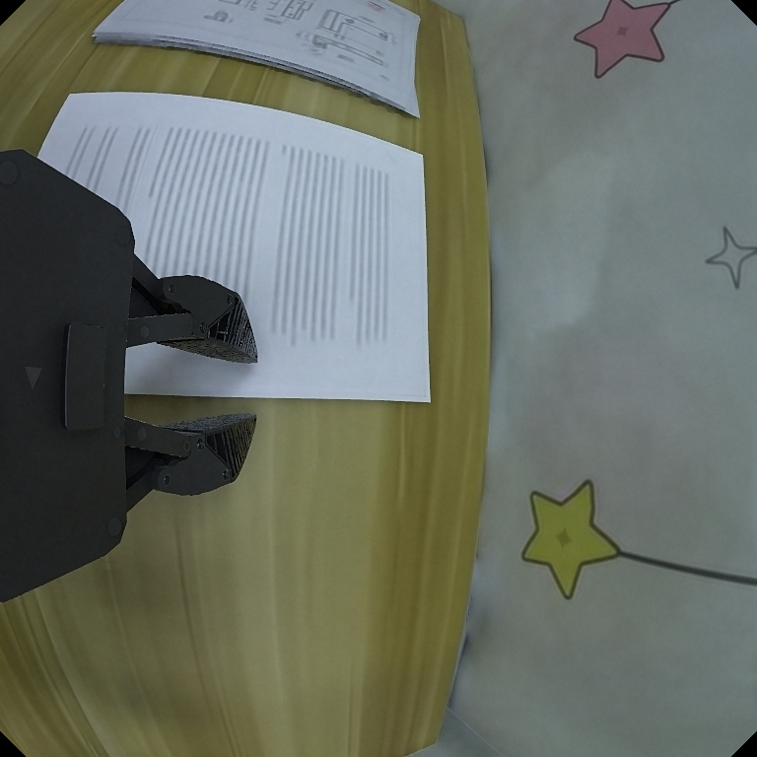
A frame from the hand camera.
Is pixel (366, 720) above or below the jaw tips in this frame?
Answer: Below
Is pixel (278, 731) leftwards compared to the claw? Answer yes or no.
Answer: Yes
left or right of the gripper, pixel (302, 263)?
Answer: Right
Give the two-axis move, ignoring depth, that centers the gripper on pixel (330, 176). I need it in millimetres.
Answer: 37 mm right and 153 mm up
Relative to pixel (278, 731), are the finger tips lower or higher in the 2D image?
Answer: Higher
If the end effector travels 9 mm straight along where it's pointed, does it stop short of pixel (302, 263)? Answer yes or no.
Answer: Yes
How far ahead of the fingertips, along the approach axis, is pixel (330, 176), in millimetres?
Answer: Approx. 29 mm
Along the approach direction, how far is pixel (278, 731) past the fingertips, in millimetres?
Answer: Approx. 5 mm
